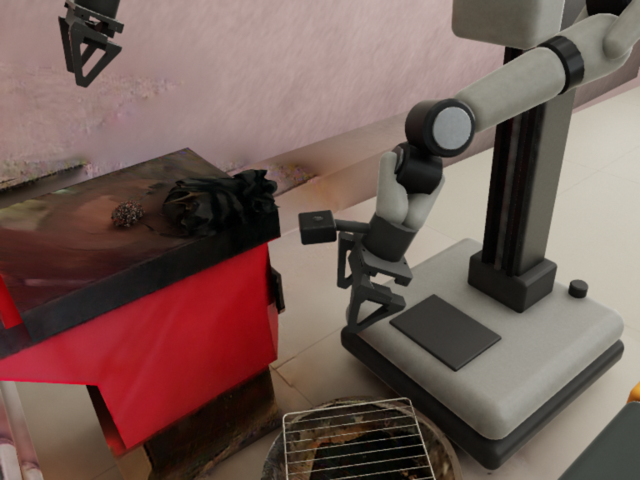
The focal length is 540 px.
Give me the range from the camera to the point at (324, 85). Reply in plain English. Depth: 2183 millimeters.
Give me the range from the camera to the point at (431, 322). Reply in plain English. Depth: 1226 millimeters.
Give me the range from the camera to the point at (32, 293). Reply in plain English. Depth: 795 millimeters.
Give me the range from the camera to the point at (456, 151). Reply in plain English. Depth: 600 millimeters.
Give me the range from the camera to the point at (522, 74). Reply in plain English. Depth: 601 millimeters.
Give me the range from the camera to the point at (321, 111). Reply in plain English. Depth: 2228 millimeters.
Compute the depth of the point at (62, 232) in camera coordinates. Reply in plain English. Around 933 millimeters.
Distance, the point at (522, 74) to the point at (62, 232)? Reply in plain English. It's about 765 millimeters.
